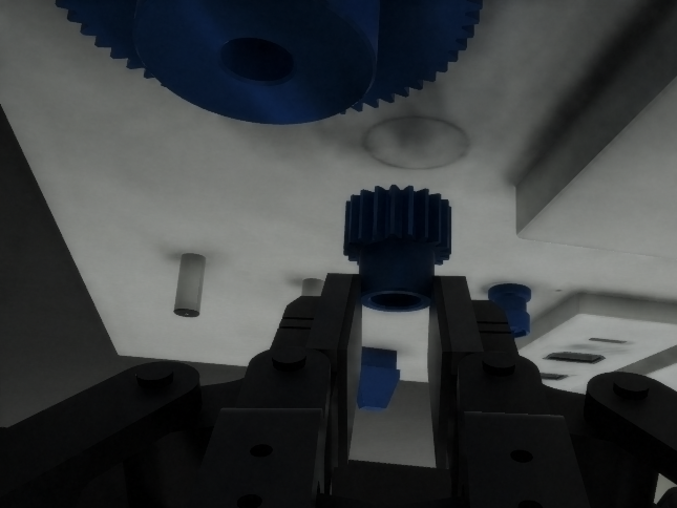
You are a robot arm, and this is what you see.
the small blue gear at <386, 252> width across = 0.02 m.
